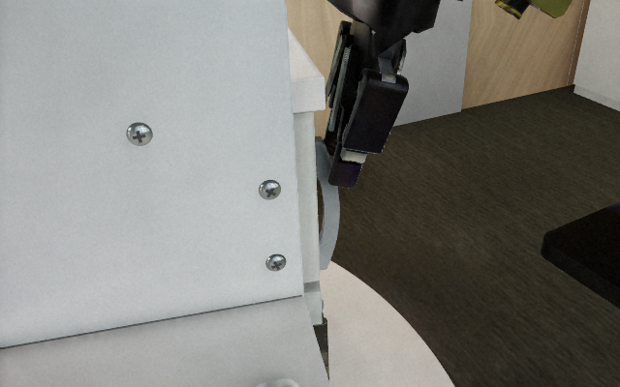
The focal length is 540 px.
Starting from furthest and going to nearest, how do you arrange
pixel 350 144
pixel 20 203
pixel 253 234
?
pixel 350 144, pixel 253 234, pixel 20 203

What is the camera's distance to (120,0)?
14.8cm

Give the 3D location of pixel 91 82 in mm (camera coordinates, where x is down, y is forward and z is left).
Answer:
(-32, 157, 63)

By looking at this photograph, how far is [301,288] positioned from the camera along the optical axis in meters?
0.213

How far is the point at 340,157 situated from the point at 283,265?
0.699 ft

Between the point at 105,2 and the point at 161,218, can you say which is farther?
the point at 161,218

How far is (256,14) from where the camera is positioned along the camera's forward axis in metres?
0.157

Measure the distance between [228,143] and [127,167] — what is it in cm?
3.3

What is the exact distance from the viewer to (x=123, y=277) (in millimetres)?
193

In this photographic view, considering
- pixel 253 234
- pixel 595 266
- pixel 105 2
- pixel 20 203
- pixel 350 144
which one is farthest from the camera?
pixel 595 266

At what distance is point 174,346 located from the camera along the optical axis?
0.195 m

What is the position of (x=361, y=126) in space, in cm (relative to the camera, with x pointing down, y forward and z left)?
(-4.4, 35.2, -3.4)

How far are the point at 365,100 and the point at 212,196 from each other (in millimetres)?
177

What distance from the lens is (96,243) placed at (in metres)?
0.184

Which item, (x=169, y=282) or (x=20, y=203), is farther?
(x=169, y=282)

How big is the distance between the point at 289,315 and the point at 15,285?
9.6 centimetres

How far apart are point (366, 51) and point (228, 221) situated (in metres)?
0.204

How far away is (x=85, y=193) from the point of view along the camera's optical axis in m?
0.174

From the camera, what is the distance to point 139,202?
0.590 ft

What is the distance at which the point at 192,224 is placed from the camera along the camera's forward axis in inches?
7.41

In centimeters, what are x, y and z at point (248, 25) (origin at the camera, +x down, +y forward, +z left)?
(-4.9, 15.8, 1.8)

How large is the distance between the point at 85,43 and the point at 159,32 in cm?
2.0

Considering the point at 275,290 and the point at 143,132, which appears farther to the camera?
the point at 275,290
